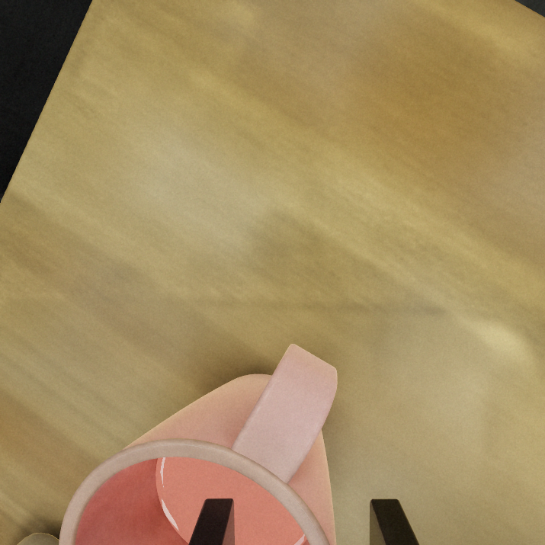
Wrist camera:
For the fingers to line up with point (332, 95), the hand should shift 0.5 in to the right.
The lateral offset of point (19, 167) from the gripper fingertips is 4.6 in to the left.
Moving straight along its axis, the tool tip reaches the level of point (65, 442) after 2.5 in.
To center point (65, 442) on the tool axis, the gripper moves 4.1 in to the left and 0.4 in down.
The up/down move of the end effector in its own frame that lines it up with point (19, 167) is 4.3 in up.
